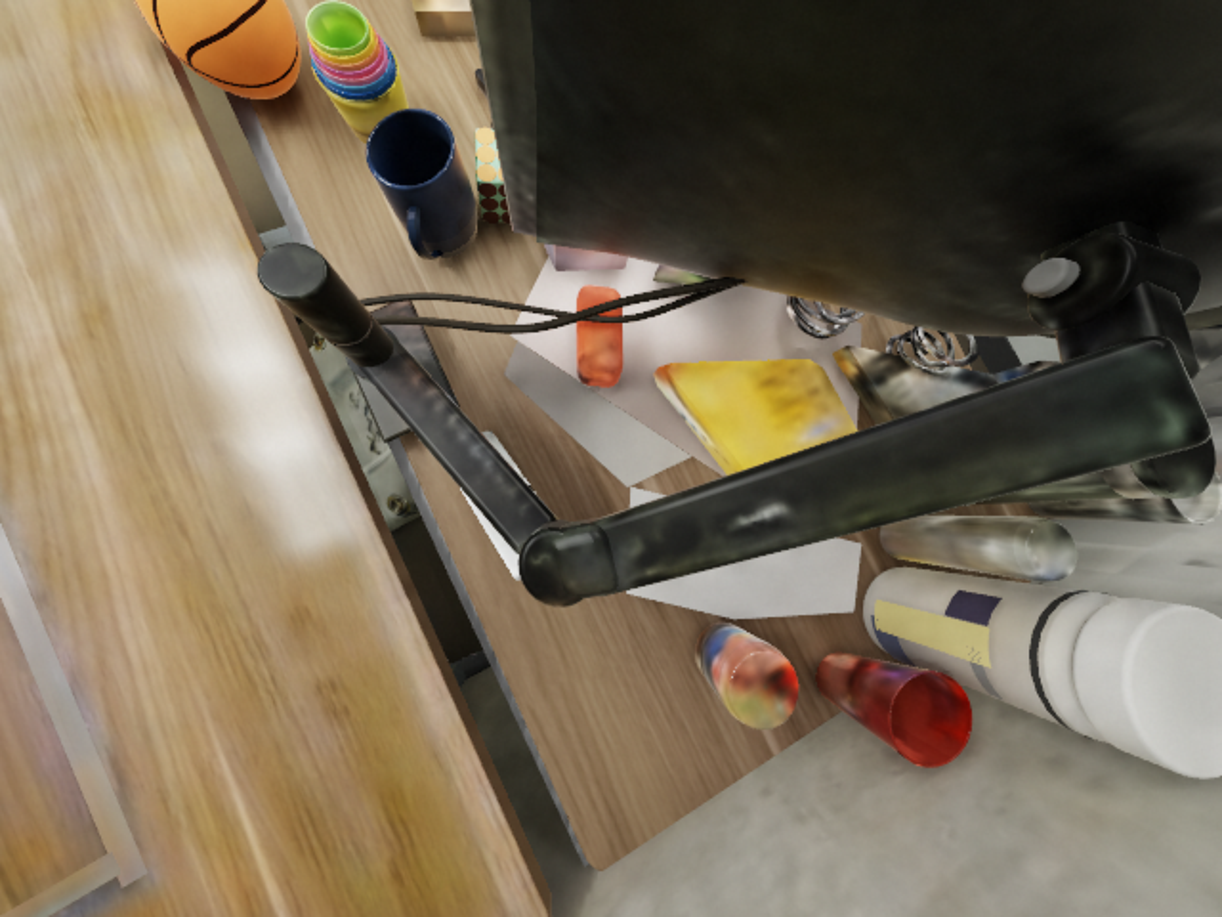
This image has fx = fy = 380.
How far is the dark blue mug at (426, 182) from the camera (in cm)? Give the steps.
Real size: about 7.8 cm
Edges: (388, 202), (463, 164)
Size in the image = sqrt((463 - 388)^2 + (202 - 164)^2) = 84 px
Depth = focal length * real size / size in the image = 380 * 7.8 / 84 = 35.3 cm
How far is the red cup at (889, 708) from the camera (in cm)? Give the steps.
Real size: about 7.6 cm
Edges: (871, 733), (920, 668)
Size in the image = sqrt((920 - 871)^2 + (733 - 668)^2) = 81 px
Depth = focal length * real size / size in the image = 380 * 7.6 / 81 = 35.7 cm
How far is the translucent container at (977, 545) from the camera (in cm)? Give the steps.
Real size: about 5.3 cm
Edges: (975, 571), (981, 515)
Size in the image = sqrt((981 - 975)^2 + (571 - 515)^2) = 56 px
Depth = focal length * real size / size in the image = 380 * 5.3 / 56 = 36.0 cm
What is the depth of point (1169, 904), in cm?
22.0
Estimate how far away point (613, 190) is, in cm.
24.1
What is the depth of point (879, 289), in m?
0.284
